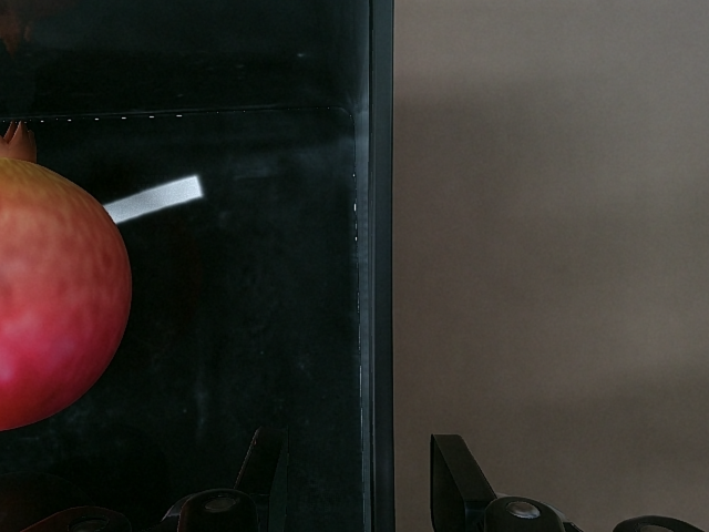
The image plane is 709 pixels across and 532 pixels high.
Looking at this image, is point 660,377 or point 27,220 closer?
point 27,220

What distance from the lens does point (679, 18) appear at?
19.7cm

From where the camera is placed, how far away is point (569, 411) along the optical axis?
202 mm

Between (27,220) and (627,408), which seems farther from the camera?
(627,408)

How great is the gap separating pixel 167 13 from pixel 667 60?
165mm

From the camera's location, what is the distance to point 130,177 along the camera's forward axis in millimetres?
201

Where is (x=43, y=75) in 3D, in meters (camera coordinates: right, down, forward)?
(-0.091, -0.055, 0.163)

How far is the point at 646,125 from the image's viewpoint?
198mm

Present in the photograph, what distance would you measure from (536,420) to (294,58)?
0.478ft

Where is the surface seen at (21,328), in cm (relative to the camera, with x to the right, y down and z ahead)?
(-8.3, 1.6, 13.9)

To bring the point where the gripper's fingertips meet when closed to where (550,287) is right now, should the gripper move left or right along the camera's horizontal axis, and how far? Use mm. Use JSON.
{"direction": "right", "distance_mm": 66}

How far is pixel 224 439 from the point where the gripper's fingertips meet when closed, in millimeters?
83

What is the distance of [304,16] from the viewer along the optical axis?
0.429ft

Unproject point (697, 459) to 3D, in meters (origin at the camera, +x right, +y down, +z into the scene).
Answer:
(0.120, 0.067, 0.201)

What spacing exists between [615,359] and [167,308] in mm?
159

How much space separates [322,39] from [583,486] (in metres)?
0.172

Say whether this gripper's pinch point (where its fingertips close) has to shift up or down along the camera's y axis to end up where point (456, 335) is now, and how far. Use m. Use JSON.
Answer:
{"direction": "up", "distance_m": 0.027}

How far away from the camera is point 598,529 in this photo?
0.203 metres

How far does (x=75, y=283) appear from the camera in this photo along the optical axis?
148 mm

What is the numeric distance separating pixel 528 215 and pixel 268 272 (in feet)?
0.307

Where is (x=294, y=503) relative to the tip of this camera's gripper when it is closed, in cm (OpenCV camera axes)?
(-2.4, 3.4, 6.6)

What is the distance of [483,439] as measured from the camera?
0.203m

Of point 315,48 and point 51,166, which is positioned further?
point 51,166

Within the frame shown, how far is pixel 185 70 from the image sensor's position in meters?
0.163
